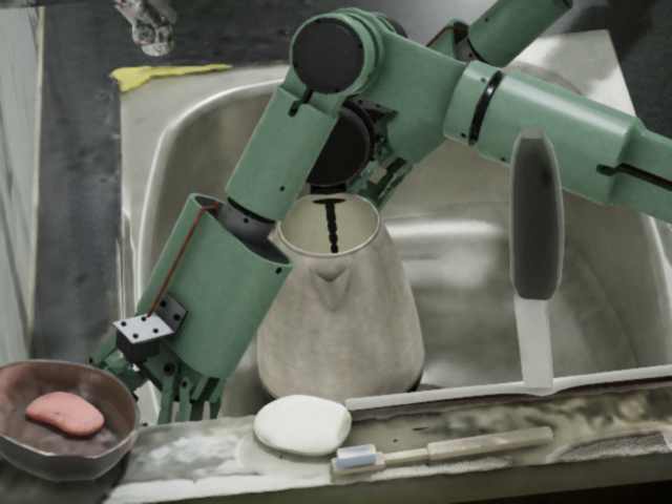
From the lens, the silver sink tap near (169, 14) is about 1.68 metres away.
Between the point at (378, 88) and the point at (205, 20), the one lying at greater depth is the point at (205, 20).
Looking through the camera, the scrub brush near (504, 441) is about 1.44 metres away.
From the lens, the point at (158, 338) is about 1.53 metres away.
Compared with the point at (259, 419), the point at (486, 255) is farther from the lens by 0.67 metres.
